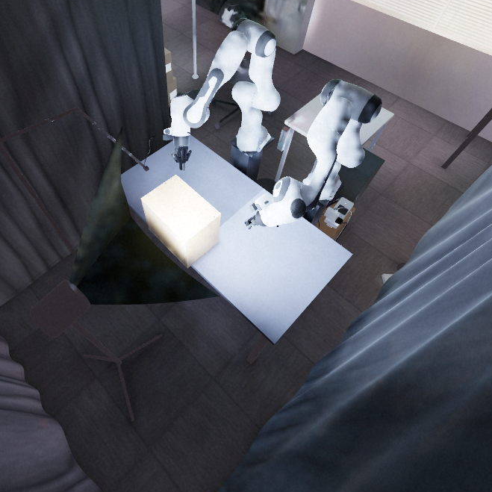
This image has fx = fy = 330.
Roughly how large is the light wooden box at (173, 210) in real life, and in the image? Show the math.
Actual span ~ 39.4 cm
Opposite edges: (153, 190), (211, 248)
Span in pixels = sqrt((211 - 153)**2 + (248 - 190)**2) = 82 px
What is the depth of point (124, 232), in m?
1.511
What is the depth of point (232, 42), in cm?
133.9
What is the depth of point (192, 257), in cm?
150.9
